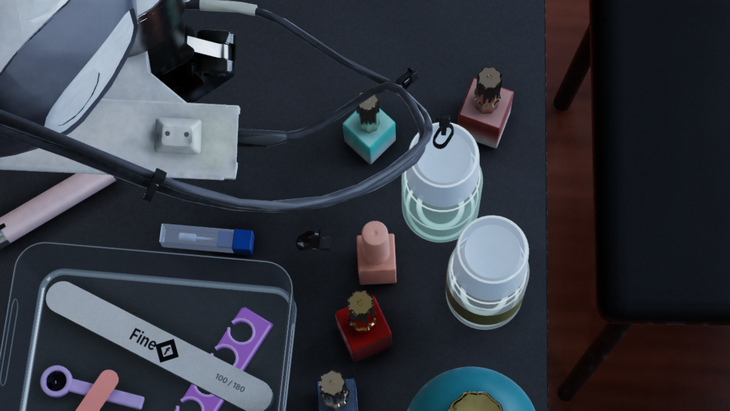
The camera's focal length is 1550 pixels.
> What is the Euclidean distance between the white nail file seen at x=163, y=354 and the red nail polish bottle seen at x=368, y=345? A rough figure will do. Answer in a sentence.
The distance separating the white nail file seen at x=163, y=354 and the red nail polish bottle seen at x=368, y=345 is roughly 6 inches.
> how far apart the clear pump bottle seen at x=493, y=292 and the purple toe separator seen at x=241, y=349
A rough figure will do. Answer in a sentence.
Taking depth into account, the clear pump bottle seen at x=493, y=292 and the purple toe separator seen at x=241, y=349 are 7 inches apart.
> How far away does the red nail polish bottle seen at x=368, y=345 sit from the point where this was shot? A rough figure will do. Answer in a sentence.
Seen from the camera, the red nail polish bottle seen at x=368, y=345 lies at a depth of 40 inches.
